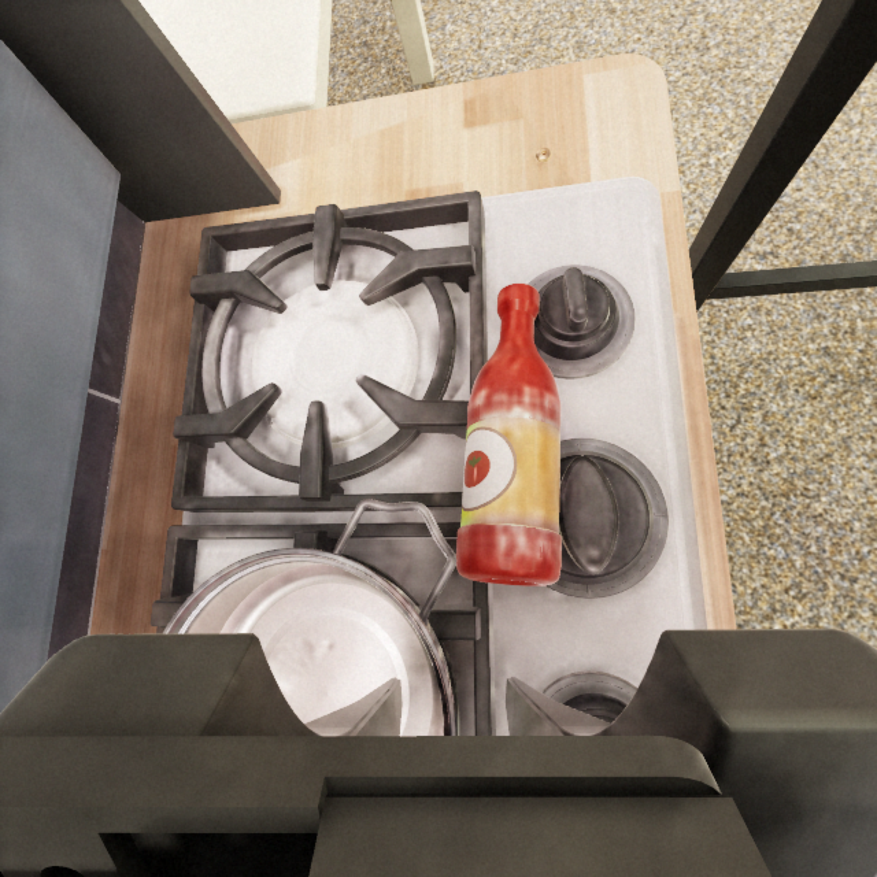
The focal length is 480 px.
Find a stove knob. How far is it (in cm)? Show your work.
Position in the image: (583, 304)
Opposite edges: (571, 360), (583, 274)
Size in the image = √((583 - 571)² + (360 - 274)²) = 87 px
True size ≈ 3.2 cm
Depth = focal length × true size / size in the image = 480 × 3.2 / 87 = 17.7 cm
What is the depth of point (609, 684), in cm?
16.8
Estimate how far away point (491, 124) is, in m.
0.239
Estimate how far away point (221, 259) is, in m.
0.235
